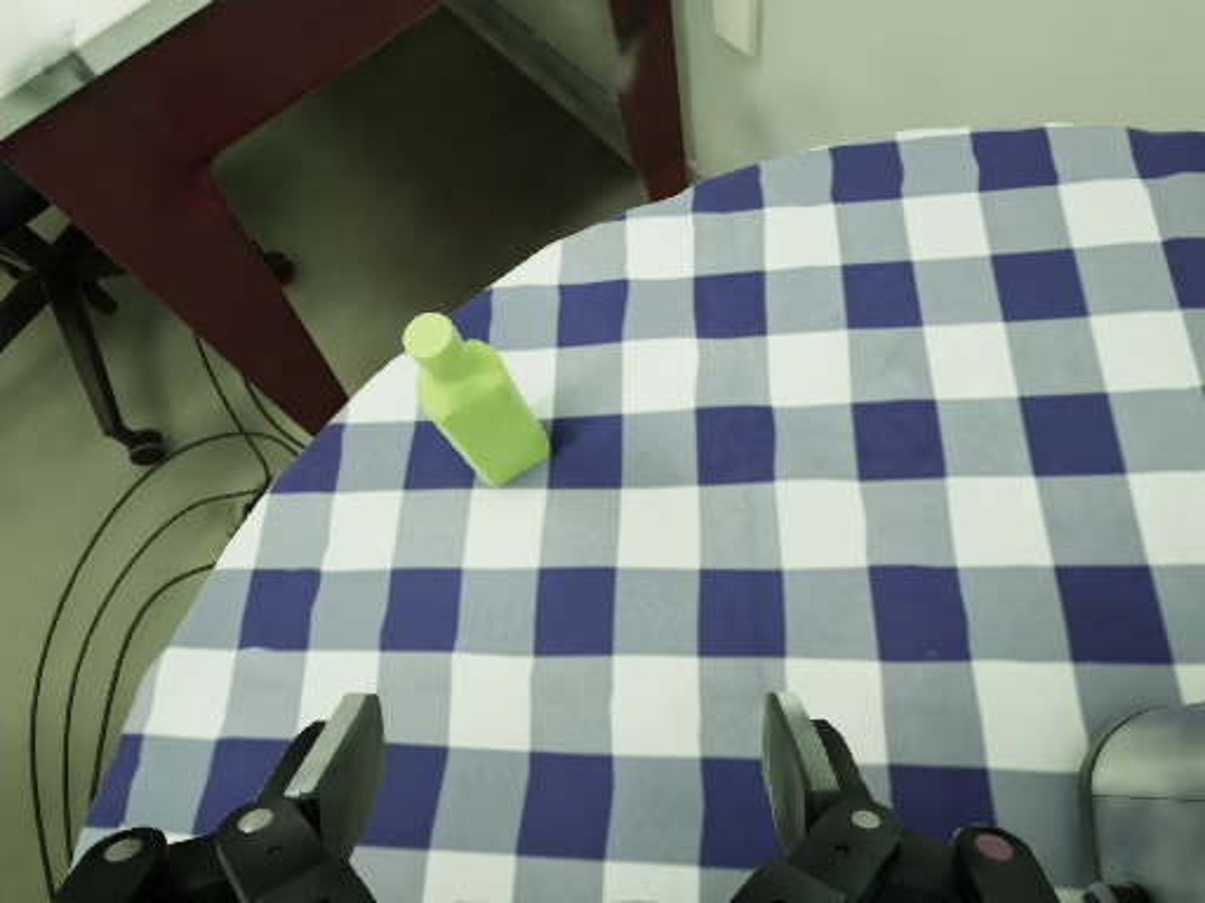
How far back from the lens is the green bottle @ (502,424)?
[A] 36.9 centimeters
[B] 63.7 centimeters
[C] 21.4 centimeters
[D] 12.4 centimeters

[A]

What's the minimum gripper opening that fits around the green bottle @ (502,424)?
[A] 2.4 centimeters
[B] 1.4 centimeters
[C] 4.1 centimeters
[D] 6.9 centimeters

[C]

